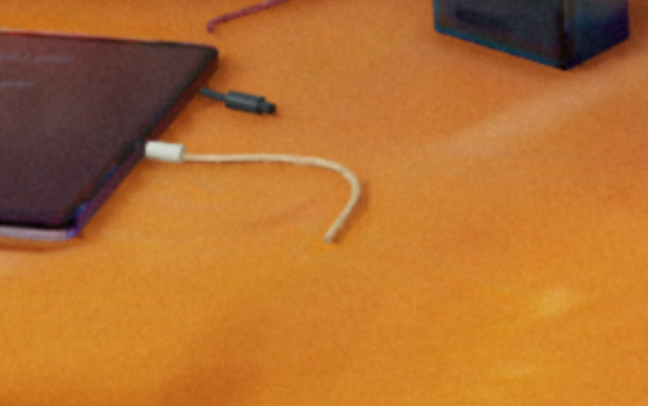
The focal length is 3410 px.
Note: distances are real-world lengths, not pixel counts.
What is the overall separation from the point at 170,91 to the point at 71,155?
68mm

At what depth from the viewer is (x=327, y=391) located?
3.887ft

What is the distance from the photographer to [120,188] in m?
1.341

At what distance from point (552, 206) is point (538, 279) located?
0.060m

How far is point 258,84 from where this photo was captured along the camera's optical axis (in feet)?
4.668

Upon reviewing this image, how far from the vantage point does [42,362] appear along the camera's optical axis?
1.216 meters

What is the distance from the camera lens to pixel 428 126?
4.512 feet

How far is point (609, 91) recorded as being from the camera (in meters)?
1.395

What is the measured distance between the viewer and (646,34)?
1445mm

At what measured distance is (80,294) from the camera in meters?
1.262

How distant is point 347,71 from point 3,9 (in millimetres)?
176

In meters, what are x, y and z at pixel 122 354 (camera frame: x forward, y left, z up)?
(1.219, 0.072, -0.054)

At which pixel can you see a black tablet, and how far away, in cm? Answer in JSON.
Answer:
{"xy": [16, 164], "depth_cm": 134.7}

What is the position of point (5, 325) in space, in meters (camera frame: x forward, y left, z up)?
(1.244, 0.116, -0.045)
